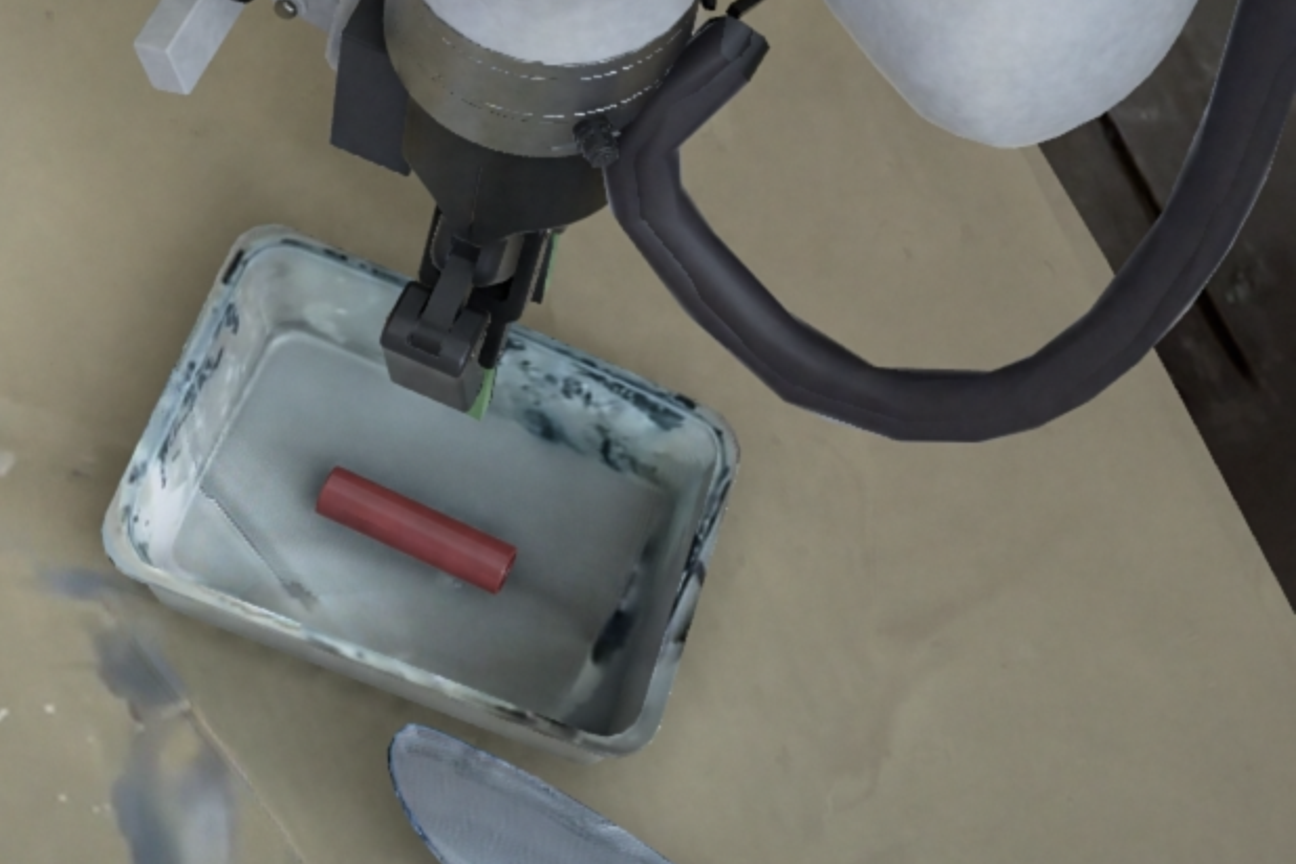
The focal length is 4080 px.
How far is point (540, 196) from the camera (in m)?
1.18
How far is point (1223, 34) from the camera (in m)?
1.74
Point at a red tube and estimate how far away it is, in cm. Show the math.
Position in the image: (454, 542)
Endpoints: (323, 487), (509, 572)
Apparent size = √((509 - 323)² + (572 - 487)²) = 205 px
Actual size ≈ 6.7 cm
Depth = focal length × actual size / apparent size = 4080 × 6.7 / 205 = 133.3 cm
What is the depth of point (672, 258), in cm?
117.1
